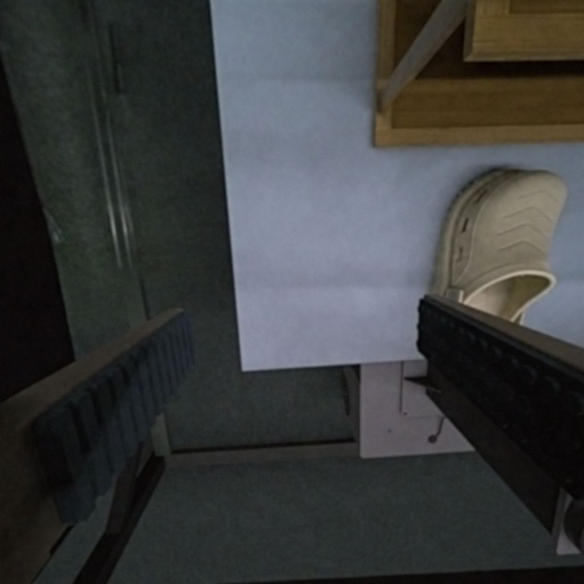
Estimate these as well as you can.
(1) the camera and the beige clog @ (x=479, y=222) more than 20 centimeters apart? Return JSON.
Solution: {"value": true}
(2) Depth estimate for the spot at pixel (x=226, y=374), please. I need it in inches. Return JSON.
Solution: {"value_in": 43.1}
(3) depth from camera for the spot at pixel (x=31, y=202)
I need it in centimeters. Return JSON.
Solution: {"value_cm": 89.7}
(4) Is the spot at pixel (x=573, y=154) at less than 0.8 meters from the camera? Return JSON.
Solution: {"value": true}
